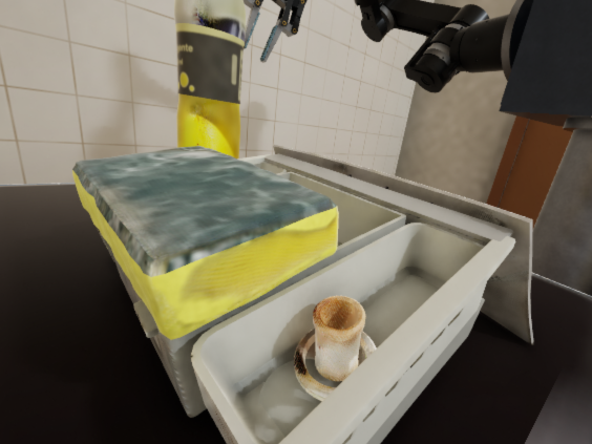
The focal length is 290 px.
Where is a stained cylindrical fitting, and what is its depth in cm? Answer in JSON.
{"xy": [343, 340], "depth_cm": 9.3}
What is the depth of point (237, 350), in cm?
9.2
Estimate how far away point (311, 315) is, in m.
0.11
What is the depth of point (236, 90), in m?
0.27
